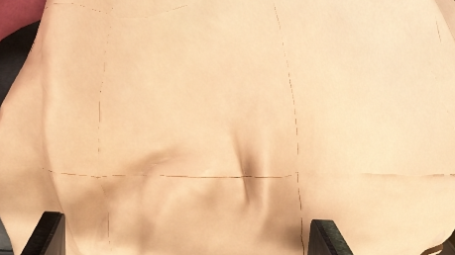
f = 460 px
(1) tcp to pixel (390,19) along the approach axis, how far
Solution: 4.9 cm
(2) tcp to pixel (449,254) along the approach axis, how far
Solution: 11.9 cm
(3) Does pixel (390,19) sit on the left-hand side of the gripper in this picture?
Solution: No
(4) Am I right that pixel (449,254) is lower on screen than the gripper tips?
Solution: Yes
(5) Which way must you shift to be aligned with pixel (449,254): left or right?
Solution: Right
